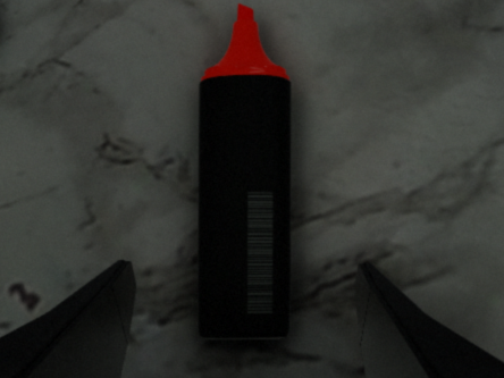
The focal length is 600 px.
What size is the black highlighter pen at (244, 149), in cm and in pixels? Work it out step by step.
Real size: about 9.4 cm
Edges: (243, 339), (245, 5)
Size in the image = sqrt((245 - 243)^2 + (339 - 5)^2) = 334 px
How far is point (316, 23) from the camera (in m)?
0.192
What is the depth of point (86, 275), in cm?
16.7
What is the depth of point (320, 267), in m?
0.165
